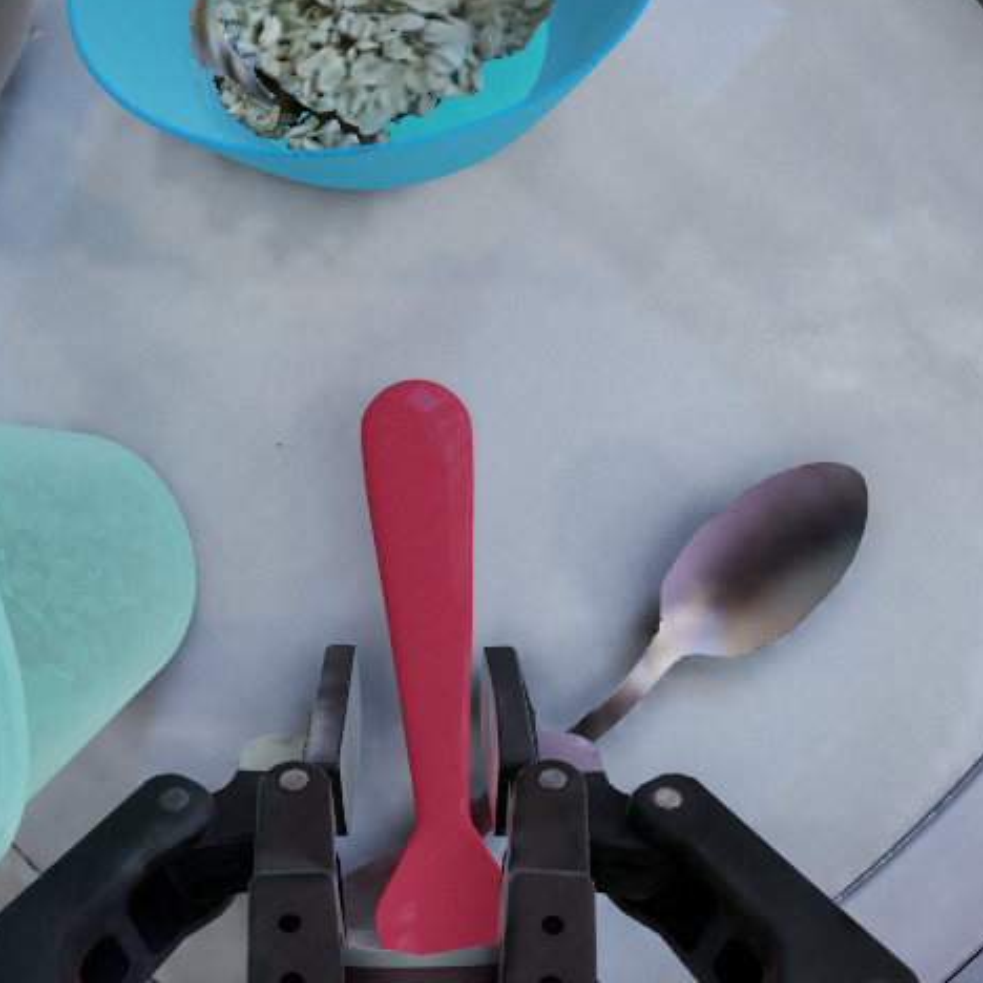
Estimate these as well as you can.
the red spoon at x=404, y=484 approach depth from the fingertips: 0.9 cm
planar TCP move to the red spoon at x=404, y=484: 0.4 cm to the left, 4.3 cm up
finger-to-spot at pixel x=15, y=421 gap: 12.1 cm
left or right from the jaws to the spot at pixel x=532, y=505: Right
the spot at pixel x=977, y=494 fingertip range: 15.6 cm
gripper approach distance the spot at pixel x=532, y=505: 1.5 cm
